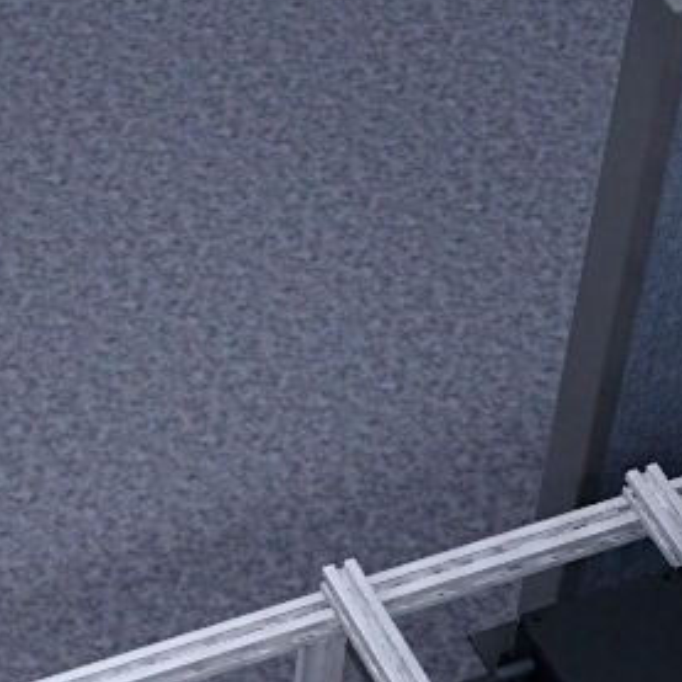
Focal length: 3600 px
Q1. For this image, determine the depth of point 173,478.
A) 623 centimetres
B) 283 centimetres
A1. B

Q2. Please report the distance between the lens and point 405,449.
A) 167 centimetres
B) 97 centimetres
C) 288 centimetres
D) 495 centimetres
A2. C

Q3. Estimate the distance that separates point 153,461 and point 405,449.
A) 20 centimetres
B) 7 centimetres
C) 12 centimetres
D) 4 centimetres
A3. A

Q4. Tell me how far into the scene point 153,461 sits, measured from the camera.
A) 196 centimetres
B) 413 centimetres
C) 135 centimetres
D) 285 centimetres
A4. D

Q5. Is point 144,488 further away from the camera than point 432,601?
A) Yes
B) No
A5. A

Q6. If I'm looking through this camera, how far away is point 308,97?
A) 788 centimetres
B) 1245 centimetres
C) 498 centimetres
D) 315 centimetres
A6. D

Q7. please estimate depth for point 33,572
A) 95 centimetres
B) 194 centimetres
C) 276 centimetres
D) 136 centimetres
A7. C

